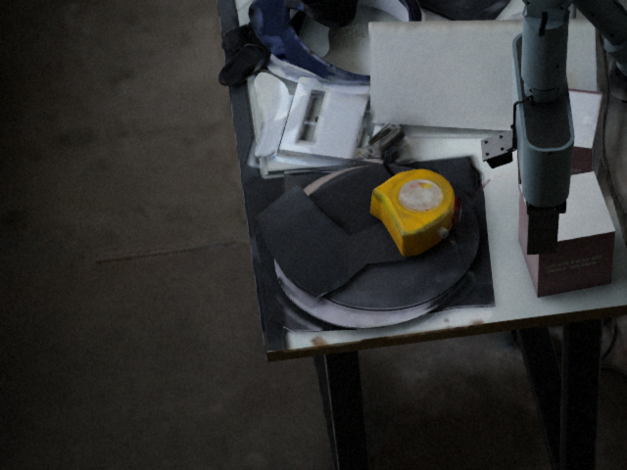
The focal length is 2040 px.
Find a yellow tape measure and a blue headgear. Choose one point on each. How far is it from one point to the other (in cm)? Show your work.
Yellow tape measure: pixel (416, 210), depth ≈ 225.8 cm
Blue headgear: pixel (286, 47), depth ≈ 248.2 cm
Difference across the image ≈ 24.9 cm
Depth difference = 248.2 − 225.8 = 22.4 cm
Total distance = √(difference across the image² + depth difference²) = √(24.9² + 22.4²) = 33.5 cm
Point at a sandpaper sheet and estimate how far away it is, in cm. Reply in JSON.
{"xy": [303, 258], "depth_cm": 227.4}
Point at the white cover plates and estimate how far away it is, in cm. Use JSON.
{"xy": [273, 95], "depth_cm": 244.8}
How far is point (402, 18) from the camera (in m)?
2.521
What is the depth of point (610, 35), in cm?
189.7
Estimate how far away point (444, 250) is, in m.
2.280
